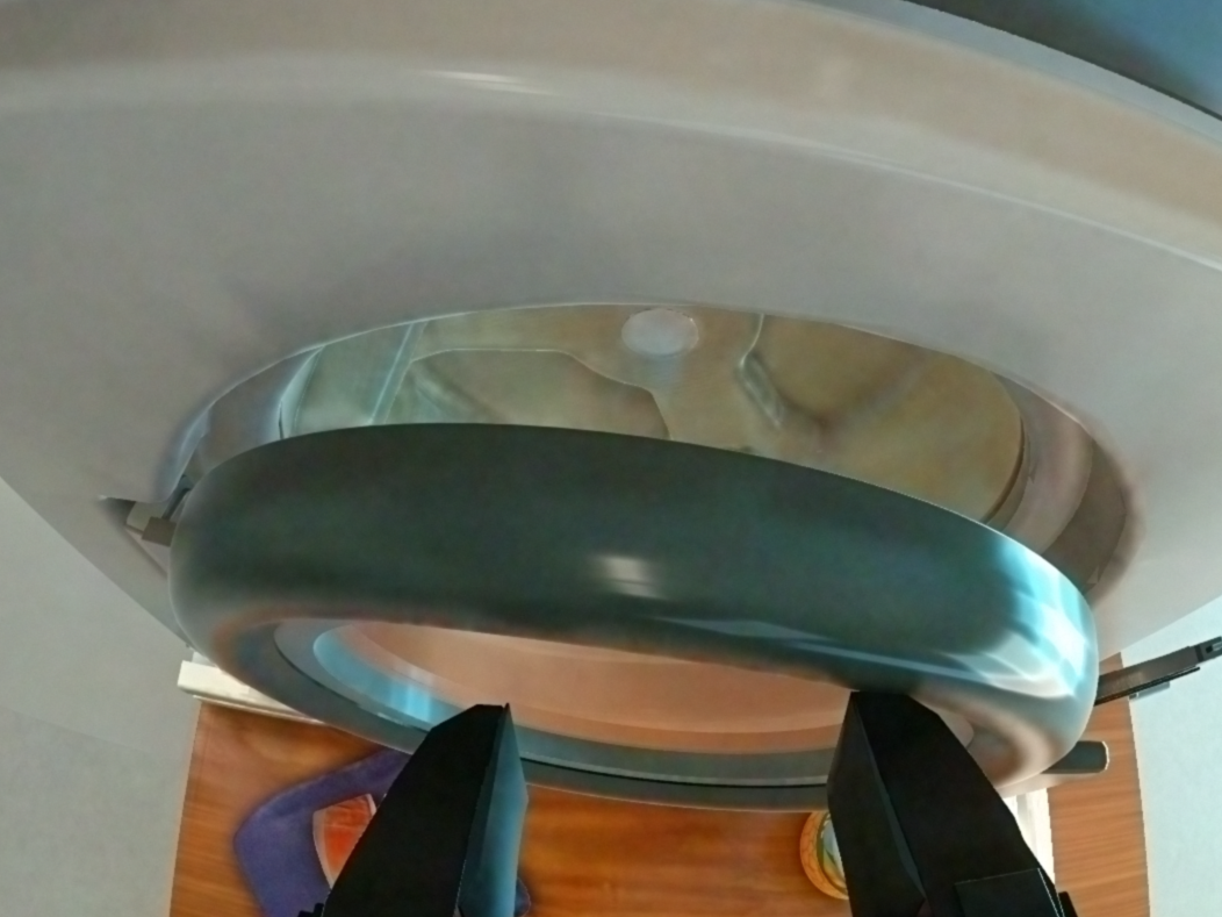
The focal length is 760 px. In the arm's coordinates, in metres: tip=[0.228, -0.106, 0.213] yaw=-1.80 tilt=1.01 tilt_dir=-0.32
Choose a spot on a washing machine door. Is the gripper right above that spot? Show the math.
Washing machine door: pixel (347, 551)
Where the gripper would land: (570, 831)
Gap right in the image ≈ -0.051 m
Gap up in the image ≈ 0.023 m
Image right, in the arm's axes = (cos(yaw), sin(yaw)) = (cos(-1.80), sin(-1.80)) = (-0.227, -0.974)
Image up, in the arm's axes = (-sin(yaw), cos(yaw)) = (0.974, -0.227)
Move = gap right · image right + gap up · image up = -0.051 · (-0.227, -0.974) + 0.023 · (0.974, -0.227) = (0.034, 0.044) m
Target = tip + move = (0.228, -0.106) + (0.034, 0.044) = (0.262, -0.062) m
Length of the move = √(0.034² + 0.044²) = 0.056 m
Lined up (within 0.02 m)? 0.056 ≥ 0.02, so no
